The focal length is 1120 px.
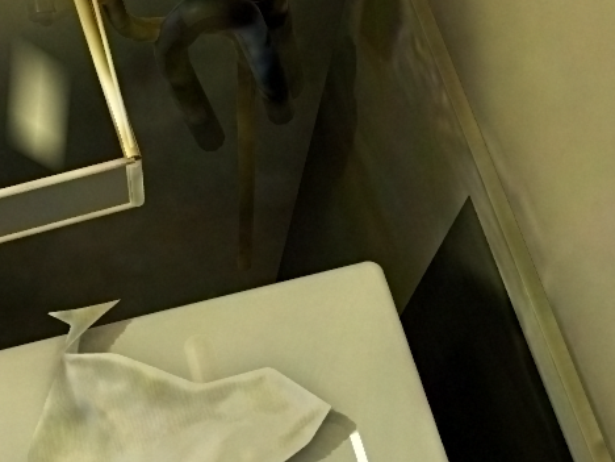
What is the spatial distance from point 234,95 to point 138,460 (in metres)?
0.520

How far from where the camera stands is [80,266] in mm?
1315

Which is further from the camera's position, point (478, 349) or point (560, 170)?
point (478, 349)

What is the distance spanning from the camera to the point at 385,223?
1.021 metres

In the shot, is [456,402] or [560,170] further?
[456,402]

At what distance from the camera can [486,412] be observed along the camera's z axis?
2.864ft

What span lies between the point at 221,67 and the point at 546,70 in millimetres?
409

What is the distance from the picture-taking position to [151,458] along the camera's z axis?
2.035 feet

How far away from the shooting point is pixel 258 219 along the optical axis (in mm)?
1368

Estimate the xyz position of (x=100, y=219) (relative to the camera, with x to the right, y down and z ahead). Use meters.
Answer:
(-0.225, -0.013, 1.217)

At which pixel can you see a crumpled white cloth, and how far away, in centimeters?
(124, 458), 62.1 centimeters

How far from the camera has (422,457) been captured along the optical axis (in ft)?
2.155

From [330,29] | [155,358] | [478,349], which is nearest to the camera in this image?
[155,358]

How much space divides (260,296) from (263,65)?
0.236m

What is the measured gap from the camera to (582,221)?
2.213ft

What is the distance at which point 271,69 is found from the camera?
0.867 meters

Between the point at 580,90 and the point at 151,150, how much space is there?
1.857ft

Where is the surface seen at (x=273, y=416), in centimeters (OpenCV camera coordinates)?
(-1.9, 10.4, 62.7)
